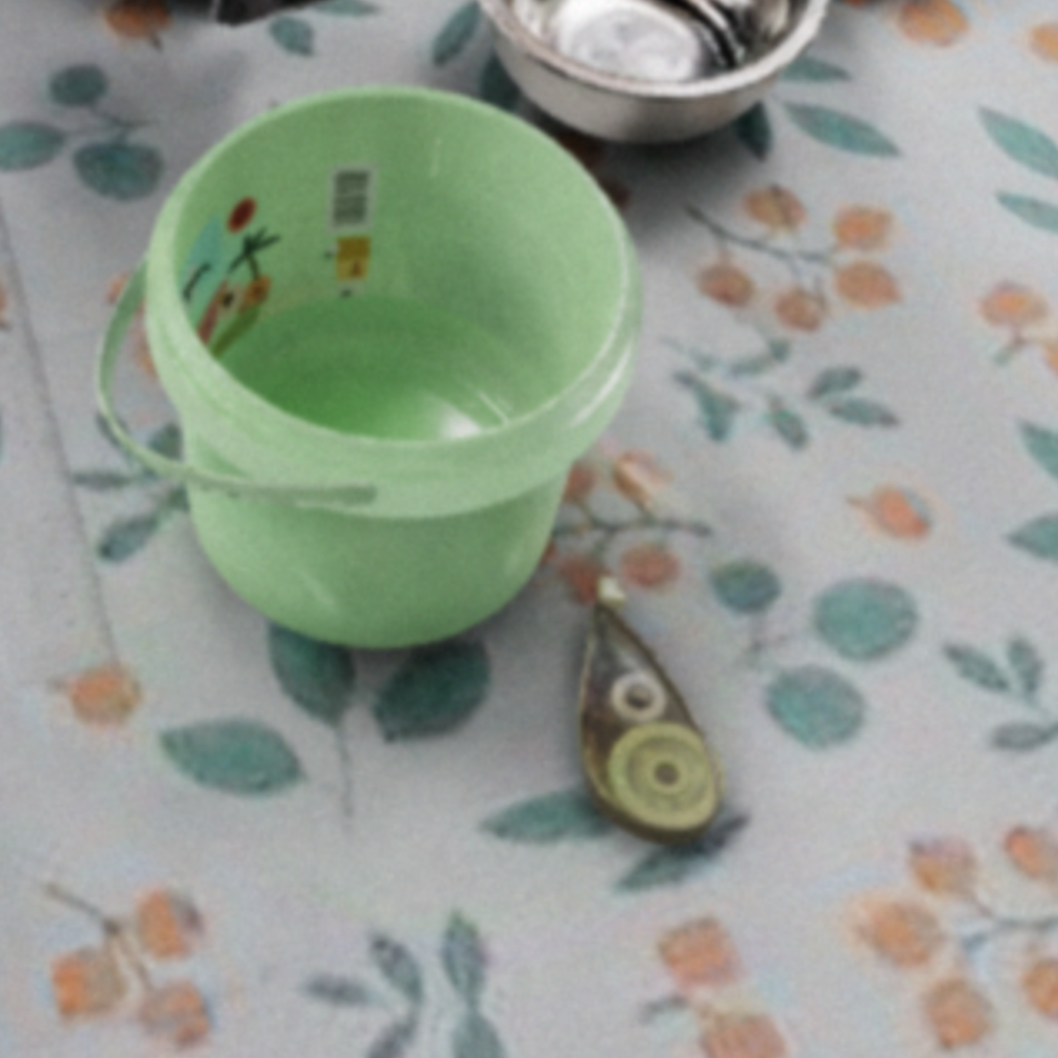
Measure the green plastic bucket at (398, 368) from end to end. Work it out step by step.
True size ≈ 17.2 cm
Edges: (240, 596), (495, 106)
Apparent size = √((495 - 240)² + (596 - 106)²) = 552 px
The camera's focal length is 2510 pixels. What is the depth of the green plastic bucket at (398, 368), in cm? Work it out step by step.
Distance from the camera = focal length · true size / apparent size = 2510 · 17.2 / 552 = 78.2 cm
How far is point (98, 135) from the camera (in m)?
0.92
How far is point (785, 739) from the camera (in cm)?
76.8
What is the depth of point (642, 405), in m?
0.85
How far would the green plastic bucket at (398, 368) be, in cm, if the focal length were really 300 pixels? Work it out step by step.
Distance from the camera = focal length · true size / apparent size = 300 · 17.2 / 552 = 9.3 cm
